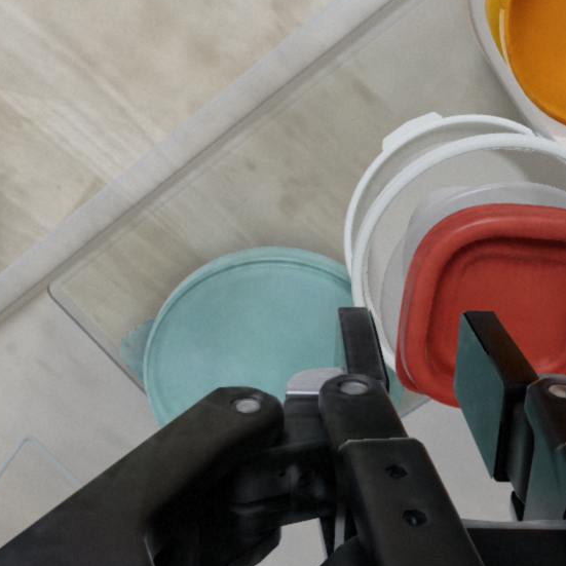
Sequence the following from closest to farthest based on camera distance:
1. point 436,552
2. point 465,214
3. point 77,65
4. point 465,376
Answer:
point 436,552
point 465,376
point 465,214
point 77,65

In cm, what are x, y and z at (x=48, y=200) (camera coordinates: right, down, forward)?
(-9.9, -3.5, 30.4)

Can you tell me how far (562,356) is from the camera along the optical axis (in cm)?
22.8

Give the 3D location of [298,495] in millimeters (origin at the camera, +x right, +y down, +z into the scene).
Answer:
(3, 35, 120)

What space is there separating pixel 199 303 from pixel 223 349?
23 millimetres

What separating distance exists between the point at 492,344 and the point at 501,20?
0.147 metres

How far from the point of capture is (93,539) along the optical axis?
8.6 centimetres

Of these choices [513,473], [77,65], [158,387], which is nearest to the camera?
[513,473]

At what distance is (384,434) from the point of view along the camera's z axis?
108mm

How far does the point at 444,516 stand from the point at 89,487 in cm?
4.6

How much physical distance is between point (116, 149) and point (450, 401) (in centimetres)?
16.7

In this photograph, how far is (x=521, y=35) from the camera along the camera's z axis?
0.857 feet

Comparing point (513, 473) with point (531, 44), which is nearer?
point (513, 473)

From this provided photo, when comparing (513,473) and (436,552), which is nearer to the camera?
(436,552)

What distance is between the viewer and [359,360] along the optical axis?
0.455 ft

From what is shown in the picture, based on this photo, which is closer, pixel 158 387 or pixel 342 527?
pixel 342 527

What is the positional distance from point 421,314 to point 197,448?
12.4 centimetres

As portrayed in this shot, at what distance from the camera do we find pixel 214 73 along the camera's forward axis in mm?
284

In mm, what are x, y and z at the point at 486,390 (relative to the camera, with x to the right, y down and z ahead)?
(40, 21, 143)

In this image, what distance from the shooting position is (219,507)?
12.0 cm

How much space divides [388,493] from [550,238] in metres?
0.140

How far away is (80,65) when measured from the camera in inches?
11.17

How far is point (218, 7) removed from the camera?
0.903ft
